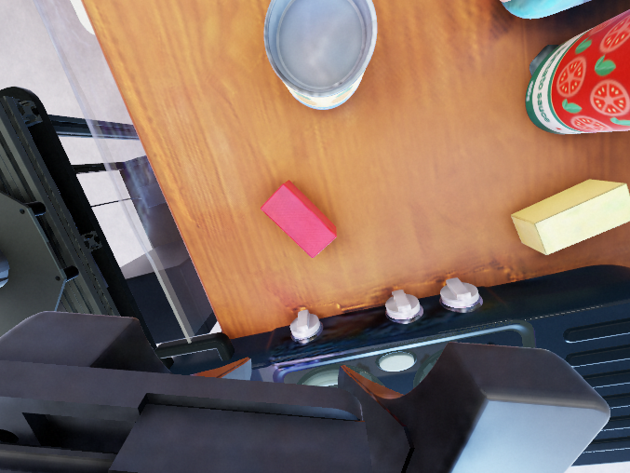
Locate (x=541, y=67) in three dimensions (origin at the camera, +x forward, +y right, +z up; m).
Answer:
(0.200, 0.159, 0.119)

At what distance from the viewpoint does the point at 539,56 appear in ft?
0.665

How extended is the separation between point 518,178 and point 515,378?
0.239m

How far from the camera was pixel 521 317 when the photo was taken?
0.726ft

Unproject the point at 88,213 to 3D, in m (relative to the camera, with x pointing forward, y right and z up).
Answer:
(0.297, -0.256, 0.026)

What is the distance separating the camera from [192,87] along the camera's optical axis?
0.222m

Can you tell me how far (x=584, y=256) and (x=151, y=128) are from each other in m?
0.391

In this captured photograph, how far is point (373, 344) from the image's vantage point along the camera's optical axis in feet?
0.776

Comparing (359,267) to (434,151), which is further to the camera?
(359,267)

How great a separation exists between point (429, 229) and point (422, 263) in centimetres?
3.2

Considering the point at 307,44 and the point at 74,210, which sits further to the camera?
the point at 74,210

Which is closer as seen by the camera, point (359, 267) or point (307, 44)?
point (307, 44)

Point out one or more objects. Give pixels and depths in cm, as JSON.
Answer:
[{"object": "yellow rectangular block", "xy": [594, 202], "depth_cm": 20.5}, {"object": "red rectangular block", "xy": [312, 229], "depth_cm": 22.3}, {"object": "white stove button", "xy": [391, 360], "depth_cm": 23.8}, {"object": "stove knob", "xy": [299, 329], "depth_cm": 25.1}]

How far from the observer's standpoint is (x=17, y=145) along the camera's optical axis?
9.38 inches

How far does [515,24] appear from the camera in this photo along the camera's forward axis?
0.653ft

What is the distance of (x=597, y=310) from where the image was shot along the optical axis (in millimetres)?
214

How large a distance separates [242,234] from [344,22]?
180 millimetres

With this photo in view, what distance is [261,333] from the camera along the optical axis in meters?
0.289
